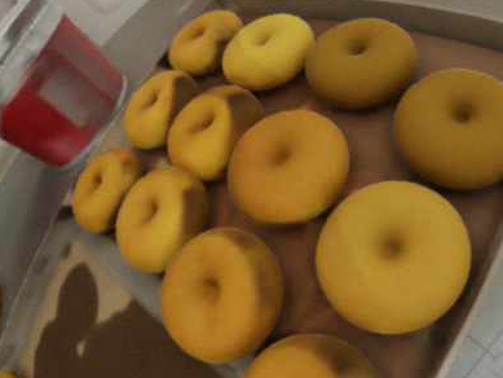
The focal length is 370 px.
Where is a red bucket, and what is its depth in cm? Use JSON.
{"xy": [36, 92], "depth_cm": 31.2}
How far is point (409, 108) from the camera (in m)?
0.22
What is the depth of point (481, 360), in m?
0.85
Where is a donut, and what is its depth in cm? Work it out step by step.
Pixel: (296, 170)
Opposite edges: (243, 214), (333, 124)
Size in pixels = √((333 - 243)² + (214 - 124)²) = 127 px
Physical size ≈ 8.5 cm
Distance = focal length × physical size / size in pixels = 370 × 8.5 / 127 = 24.8 cm
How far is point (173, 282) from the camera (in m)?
0.24
